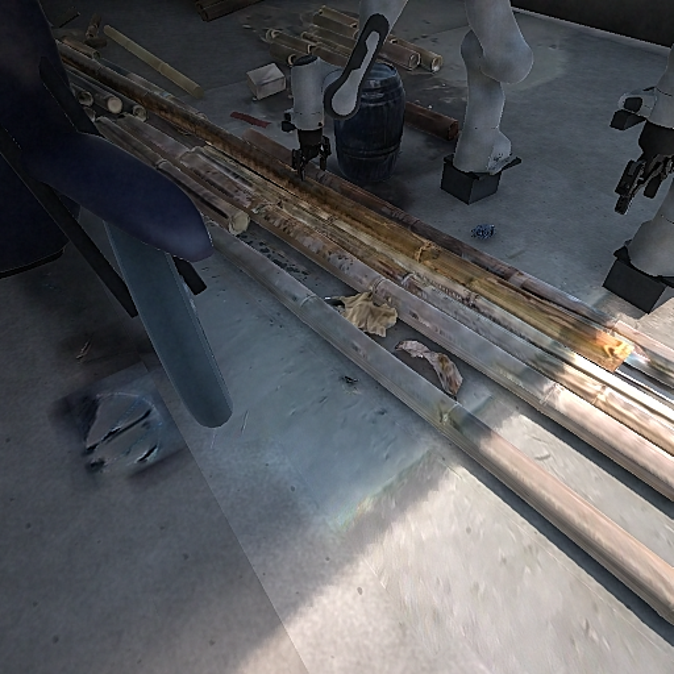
What is the depth value of the grey bamboo pole at (299,299) in m? No need to be exact. 1.2 m
Depth check: is the brown bamboo pole at (311,190) in front of the dry leaf at (358,316) from the camera's point of view? No
Tell me the distance from the viewpoint to the block at (267,77). [m] No need to be exact. 2.3 m
